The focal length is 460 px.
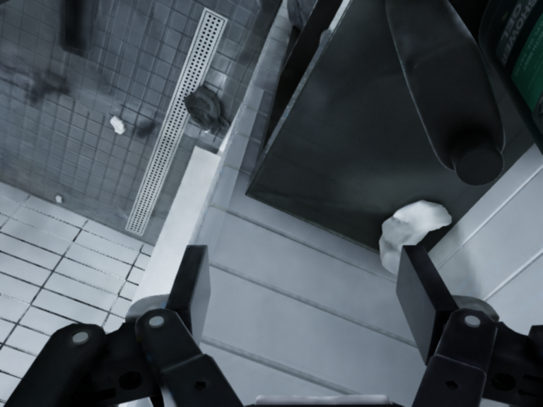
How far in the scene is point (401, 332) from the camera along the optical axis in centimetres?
44.1

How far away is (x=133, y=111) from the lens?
149.4 cm

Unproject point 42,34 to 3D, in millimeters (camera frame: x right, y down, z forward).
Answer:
(-682, -503, 1384)

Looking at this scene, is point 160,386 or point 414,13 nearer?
point 160,386

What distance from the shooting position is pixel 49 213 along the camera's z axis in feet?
5.71

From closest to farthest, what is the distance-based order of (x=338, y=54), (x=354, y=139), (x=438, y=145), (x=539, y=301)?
(x=438, y=145), (x=539, y=301), (x=338, y=54), (x=354, y=139)

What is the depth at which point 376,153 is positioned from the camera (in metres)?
0.44

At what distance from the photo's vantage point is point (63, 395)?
103 mm

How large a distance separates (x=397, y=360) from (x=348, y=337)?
0.05 meters

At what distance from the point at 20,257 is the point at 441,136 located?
5.287 feet

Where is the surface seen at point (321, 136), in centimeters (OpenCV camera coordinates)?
(4.7, -6.3, 43.4)

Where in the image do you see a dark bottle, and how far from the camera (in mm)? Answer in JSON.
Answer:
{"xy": [433, 38], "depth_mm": 247}

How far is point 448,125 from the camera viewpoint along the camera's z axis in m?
0.26

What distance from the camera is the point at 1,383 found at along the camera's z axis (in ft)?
4.15

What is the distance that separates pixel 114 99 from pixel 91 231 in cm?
55.3

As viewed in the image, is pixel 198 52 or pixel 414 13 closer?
pixel 414 13

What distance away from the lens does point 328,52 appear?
0.39m

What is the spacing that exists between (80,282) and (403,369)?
1.43 meters
